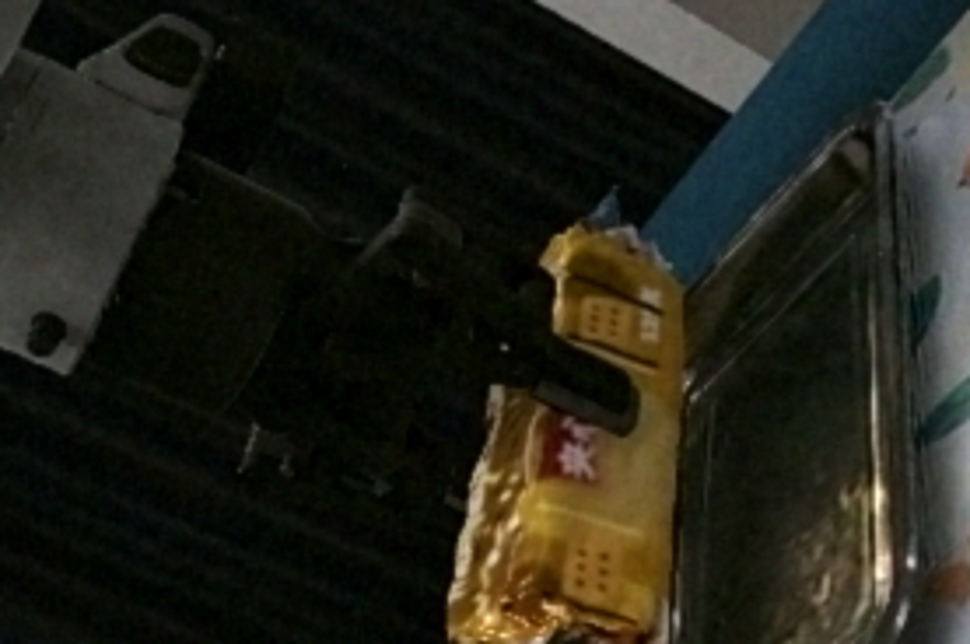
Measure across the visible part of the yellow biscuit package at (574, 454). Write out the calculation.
Real size ≈ 6.6 cm
Edges: (483, 450), (675, 460)
Size in pixels = √((675 - 483)² + (460 - 450)²) = 192 px
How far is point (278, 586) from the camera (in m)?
1.04
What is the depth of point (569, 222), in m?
1.04
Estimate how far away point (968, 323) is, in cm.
49.2
